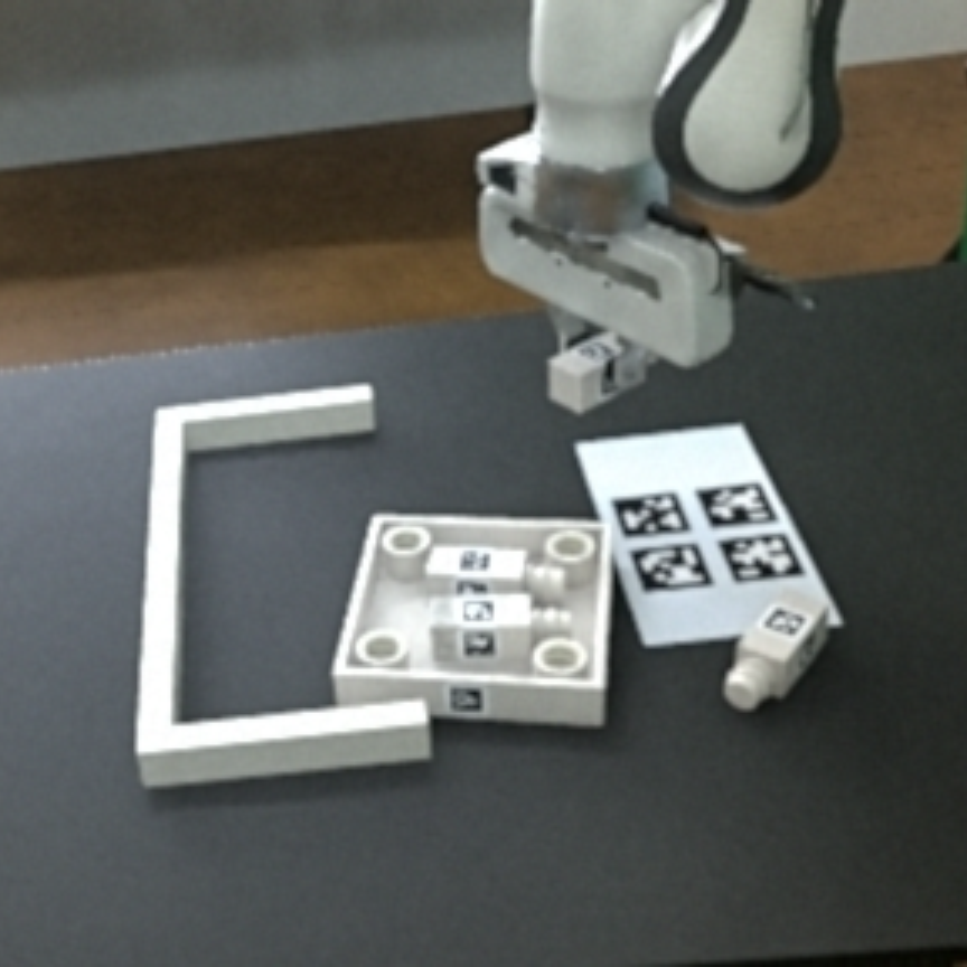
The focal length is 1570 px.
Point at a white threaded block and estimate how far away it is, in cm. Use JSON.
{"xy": [780, 656], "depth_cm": 93.4}
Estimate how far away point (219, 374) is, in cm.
134.1
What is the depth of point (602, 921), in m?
0.831
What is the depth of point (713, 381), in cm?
124.0
